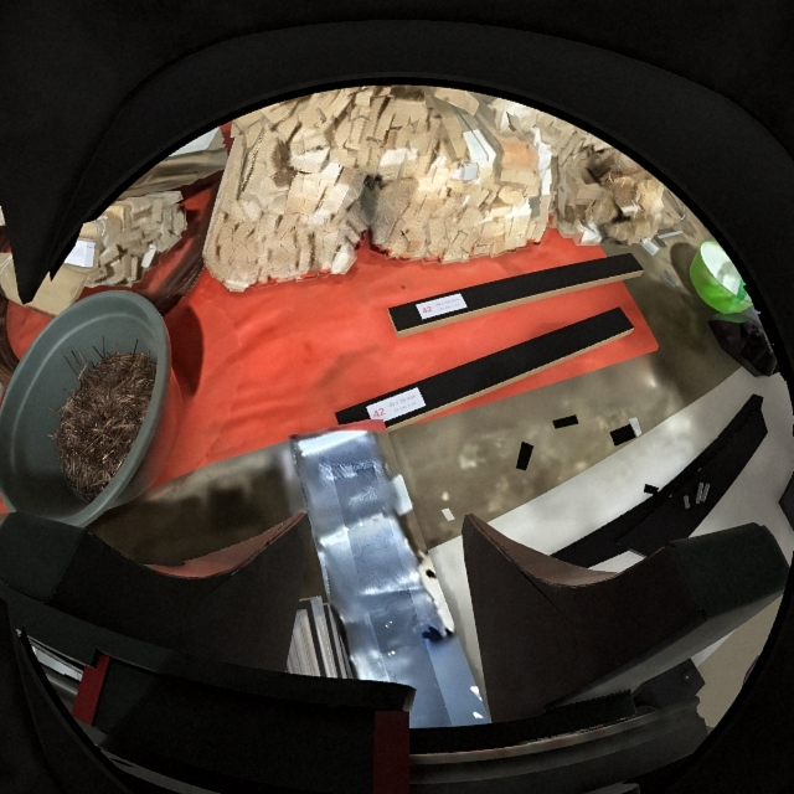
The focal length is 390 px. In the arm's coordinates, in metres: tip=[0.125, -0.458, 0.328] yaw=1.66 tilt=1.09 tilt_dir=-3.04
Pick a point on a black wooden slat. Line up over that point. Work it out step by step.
Black wooden slat: at (498, 375)
Where the gripper would land: (399, 547)
Error right in the picture ≈ 0.115 m
Error up in the picture ≈ 0.194 m
Picture right, in the arm's axes = (cos(yaw), sin(yaw)) = (cos(1.66), sin(1.66)) = (-0.089, 0.996)
Picture up, in the arm's axes = (-sin(yaw), cos(yaw)) = (-0.996, -0.089)
Move = error right · picture right + error up · picture up = 0.115 · (-0.089, 0.996) + 0.194 · (-0.996, -0.089) = (-0.203, 0.097) m
New position = tip + move = (0.125, -0.458) + (-0.203, 0.097) = (-0.078, -0.361) m
Distance to move = √((-0.203)² + 0.097²) = 0.225 m
Lined up before the move (within 0.02 m)? 0.225 ≥ 0.02, so no
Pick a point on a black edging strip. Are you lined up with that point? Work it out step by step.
Black edging strip: at (669, 522)
Where the gripper would land: (399, 547)
Error right in the picture ≈ 0.319 m
Error up in the picture ≈ 0.004 m
Picture right, in the arm's axes = (cos(yaw), sin(yaw)) = (cos(1.66), sin(1.66)) = (-0.089, 0.996)
Picture up, in the arm's axes = (-sin(yaw), cos(yaw)) = (-0.996, -0.089)
Move = error right · picture right + error up · picture up = 0.319 · (-0.089, 0.996) + 0.004 · (-0.996, -0.089) = (-0.032, 0.317) m
New position = tip + move = (0.125, -0.458) + (-0.032, 0.317) = (0.093, -0.141) m
Distance to move = √((-0.032)² + 0.317²) = 0.319 m
Lined up (within 0.02 m)? 0.319 ≥ 0.02, so no
